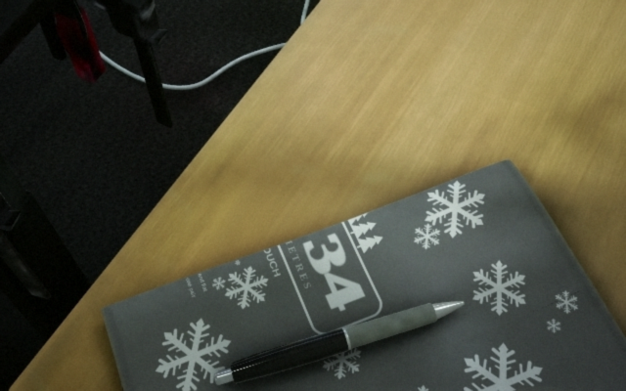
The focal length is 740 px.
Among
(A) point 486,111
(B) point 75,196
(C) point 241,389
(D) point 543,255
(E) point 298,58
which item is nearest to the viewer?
(C) point 241,389

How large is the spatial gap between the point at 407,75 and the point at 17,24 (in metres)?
0.27

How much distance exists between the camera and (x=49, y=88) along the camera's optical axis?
157.1 centimetres

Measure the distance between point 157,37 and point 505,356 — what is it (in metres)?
0.35

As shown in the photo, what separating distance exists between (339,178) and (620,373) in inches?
8.06

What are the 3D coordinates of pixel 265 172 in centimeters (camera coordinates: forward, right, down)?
(50.0, -3.2, -1.5)

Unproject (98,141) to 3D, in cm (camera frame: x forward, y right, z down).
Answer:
(148.6, -42.8, -10.8)

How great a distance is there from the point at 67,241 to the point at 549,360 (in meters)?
1.11

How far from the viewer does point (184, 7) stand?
1696 millimetres

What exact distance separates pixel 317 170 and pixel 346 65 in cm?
9.9

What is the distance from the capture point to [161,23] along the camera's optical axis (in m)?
1.67

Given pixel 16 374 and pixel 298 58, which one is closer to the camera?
pixel 298 58

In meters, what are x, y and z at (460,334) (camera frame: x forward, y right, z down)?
(0.416, 0.082, 0.078)

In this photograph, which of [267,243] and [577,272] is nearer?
[577,272]

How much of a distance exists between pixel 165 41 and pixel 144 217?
458 mm

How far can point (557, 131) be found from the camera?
1.644 feet

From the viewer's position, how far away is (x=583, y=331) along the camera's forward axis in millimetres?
410

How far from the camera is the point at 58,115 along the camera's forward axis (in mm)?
1527

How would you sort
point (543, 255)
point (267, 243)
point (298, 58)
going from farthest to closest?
point (298, 58) → point (267, 243) → point (543, 255)

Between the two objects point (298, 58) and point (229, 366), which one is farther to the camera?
point (298, 58)

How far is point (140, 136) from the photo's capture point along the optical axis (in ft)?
4.88

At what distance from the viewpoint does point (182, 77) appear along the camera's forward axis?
1574 mm

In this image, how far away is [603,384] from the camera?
1.294 feet
